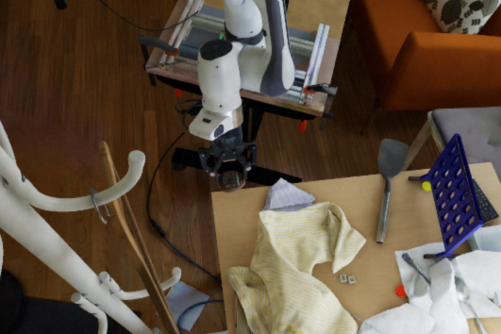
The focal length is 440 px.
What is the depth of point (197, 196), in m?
2.06
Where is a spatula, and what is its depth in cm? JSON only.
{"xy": [388, 158], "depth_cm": 135.4}
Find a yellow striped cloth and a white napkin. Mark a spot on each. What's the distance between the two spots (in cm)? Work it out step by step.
Yellow striped cloth: at (274, 287), depth ≈ 105.1 cm
White napkin: at (442, 301), depth ≈ 115.6 cm
Difference across the image ≈ 44.3 cm
Depth difference = 115.6 - 105.1 = 10.5 cm
Total distance = sqrt(difference across the image^2 + depth difference^2) = sqrt(44.3^2 + 10.5^2) = 45.5 cm
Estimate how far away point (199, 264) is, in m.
1.92
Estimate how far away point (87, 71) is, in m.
2.30
